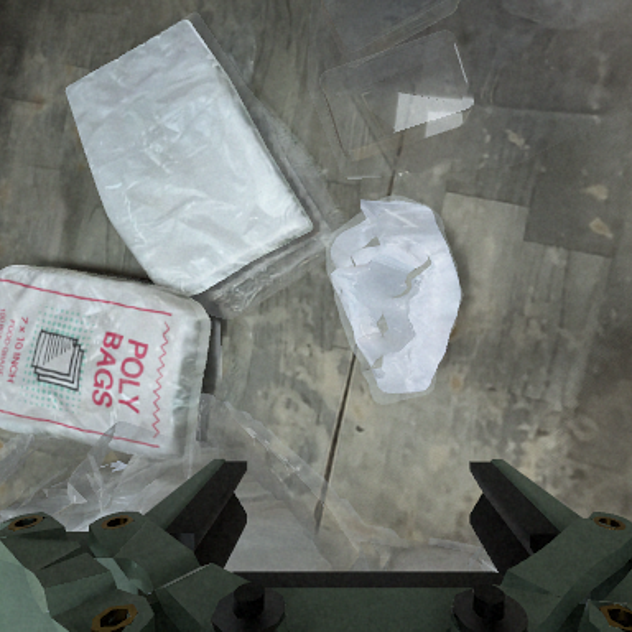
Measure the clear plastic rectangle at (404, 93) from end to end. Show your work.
Actual size ≈ 12.3 cm
Endpoints: (330, 118), (467, 73)
Size in the image = sqrt((467 - 330)^2 + (118 - 73)^2) = 144 px
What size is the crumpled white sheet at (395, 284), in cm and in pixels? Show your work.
Actual size ≈ 15.0 cm
Endpoints: (372, 200), (427, 394)
Size in the image = sqrt((427 - 372)^2 + (394 - 200)^2) = 202 px
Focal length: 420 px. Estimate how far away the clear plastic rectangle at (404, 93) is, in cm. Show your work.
Depth = focal length * actual size / size in the image = 420 * 12.3 / 144 = 35.9 cm
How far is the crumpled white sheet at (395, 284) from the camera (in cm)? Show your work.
Depth = focal length * actual size / size in the image = 420 * 15.0 / 202 = 31.2 cm
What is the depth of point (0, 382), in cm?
43.2
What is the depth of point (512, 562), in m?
0.112
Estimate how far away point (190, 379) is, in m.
0.403
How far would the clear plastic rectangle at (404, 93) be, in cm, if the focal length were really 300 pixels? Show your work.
Depth = focal length * actual size / size in the image = 300 * 12.3 / 144 = 25.6 cm
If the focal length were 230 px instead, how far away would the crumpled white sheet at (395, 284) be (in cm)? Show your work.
Depth = focal length * actual size / size in the image = 230 * 15.0 / 202 = 17.1 cm
